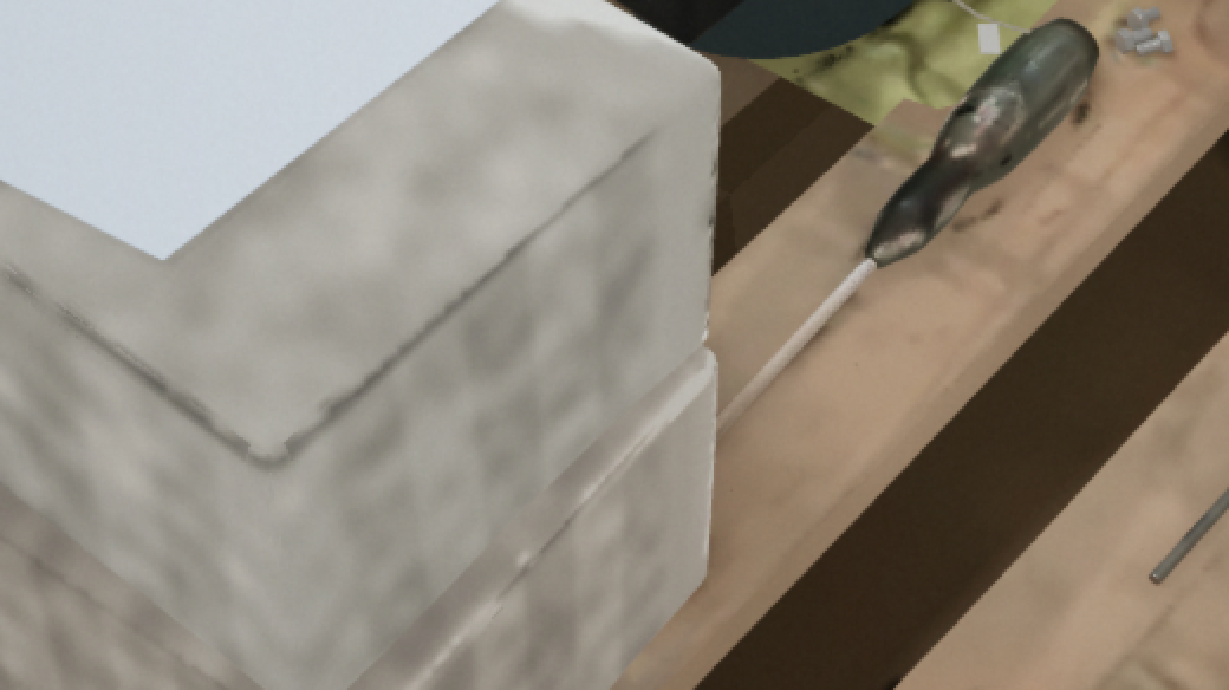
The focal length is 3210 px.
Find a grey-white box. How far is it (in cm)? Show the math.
Location: (419, 346)
Opposite edges: (68, 536), (614, 6)
Apparent span = √((614 - 68)² + (536 - 6)²) = 761 px
Actual span ≈ 20.9 cm
Distance from the camera = focal length · actual span / apparent span = 3210 · 20.9 / 761 = 88.2 cm
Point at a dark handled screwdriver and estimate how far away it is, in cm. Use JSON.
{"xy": [965, 142], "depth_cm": 115.3}
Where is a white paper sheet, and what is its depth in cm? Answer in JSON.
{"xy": [150, 69], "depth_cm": 85.2}
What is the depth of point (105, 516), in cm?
87.1
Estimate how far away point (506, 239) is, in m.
0.825
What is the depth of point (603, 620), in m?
0.985
